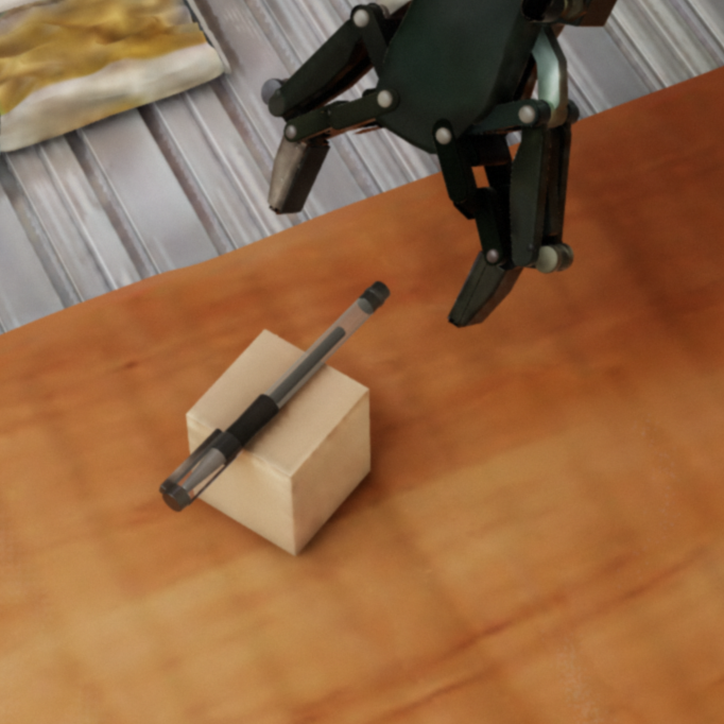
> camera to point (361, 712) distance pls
1.25m, roughly.
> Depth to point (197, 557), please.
Roughly 1.30m.
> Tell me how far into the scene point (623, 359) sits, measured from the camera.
Roughly 1.36m.
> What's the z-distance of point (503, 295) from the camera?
About 1.26m.
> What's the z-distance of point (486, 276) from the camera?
1.25m or so.
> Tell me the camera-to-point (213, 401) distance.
I'd estimate 1.27m.
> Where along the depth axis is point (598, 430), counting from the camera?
Roughly 1.34m from the viewpoint.
